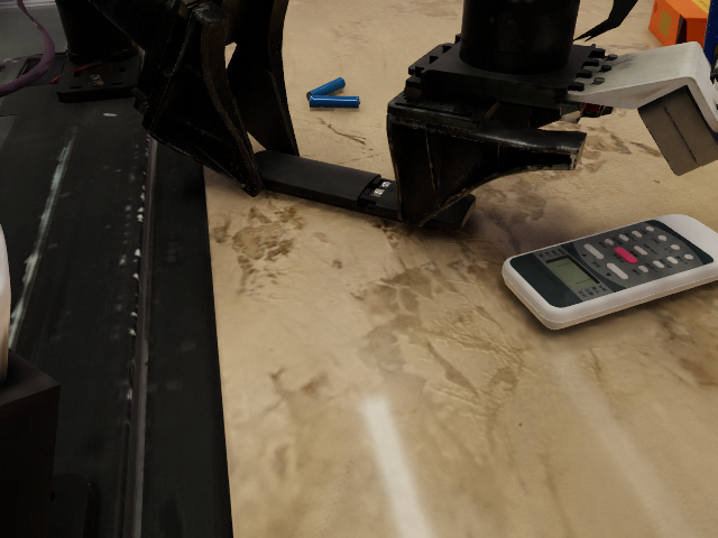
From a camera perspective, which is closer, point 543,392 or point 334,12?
point 543,392

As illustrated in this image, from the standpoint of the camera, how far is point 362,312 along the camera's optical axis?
33.4 centimetres

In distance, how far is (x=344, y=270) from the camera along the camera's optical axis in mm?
364

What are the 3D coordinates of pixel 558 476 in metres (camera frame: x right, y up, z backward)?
(0.080, -0.083, -0.252)

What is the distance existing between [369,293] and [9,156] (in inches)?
12.29

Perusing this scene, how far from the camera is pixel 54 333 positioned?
32.0cm

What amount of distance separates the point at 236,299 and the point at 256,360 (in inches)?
1.95

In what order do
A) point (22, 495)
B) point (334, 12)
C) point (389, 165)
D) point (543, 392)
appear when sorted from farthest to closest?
point (334, 12)
point (389, 165)
point (543, 392)
point (22, 495)

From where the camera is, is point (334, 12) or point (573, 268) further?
point (334, 12)

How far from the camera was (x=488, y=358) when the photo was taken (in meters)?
0.30

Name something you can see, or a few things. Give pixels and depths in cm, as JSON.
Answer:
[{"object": "white remote control", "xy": [597, 289], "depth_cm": 31.7}, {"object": "black remote control", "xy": [327, 184], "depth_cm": 41.6}, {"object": "blue battery", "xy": [356, 102], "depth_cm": 54.1}]

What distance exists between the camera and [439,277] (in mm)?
357

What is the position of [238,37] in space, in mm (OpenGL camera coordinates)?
(-81, 156, -424)

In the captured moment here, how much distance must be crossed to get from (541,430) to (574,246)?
0.12 m

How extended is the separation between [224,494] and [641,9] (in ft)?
2.50

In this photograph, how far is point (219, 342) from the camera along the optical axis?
0.32 metres

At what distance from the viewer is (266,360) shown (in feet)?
1.01

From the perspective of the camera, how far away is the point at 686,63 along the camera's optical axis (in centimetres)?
28.4
